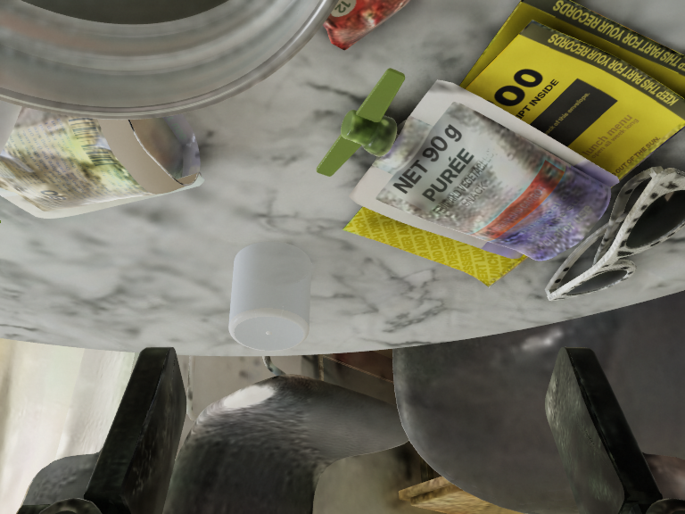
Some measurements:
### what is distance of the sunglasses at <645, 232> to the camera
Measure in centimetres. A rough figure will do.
32 cm

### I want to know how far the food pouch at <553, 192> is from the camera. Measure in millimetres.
284 mm

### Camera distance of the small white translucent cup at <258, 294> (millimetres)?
327 mm

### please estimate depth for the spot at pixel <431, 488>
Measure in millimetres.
1712 mm

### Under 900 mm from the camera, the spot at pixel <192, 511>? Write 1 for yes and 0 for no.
0

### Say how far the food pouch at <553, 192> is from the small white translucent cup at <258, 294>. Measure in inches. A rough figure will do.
6 in

